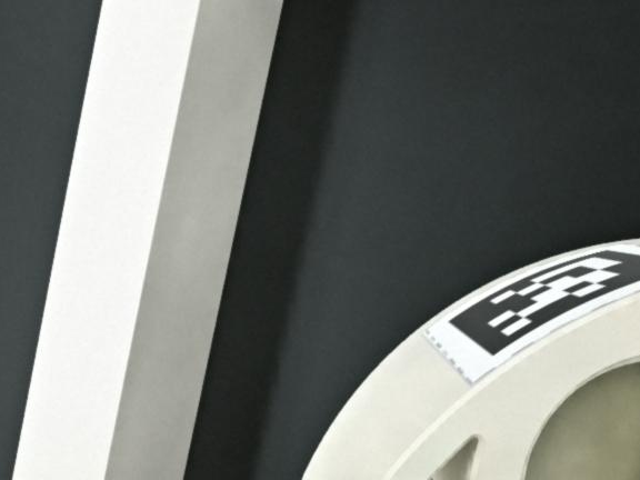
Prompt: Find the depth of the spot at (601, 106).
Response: Roughly 129 mm.

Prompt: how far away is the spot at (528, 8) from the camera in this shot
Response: About 133 mm.

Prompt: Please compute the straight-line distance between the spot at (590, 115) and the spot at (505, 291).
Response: Best guess: 58 mm.

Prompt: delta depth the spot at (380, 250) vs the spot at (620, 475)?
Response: The spot at (380, 250) is 53 mm farther back.

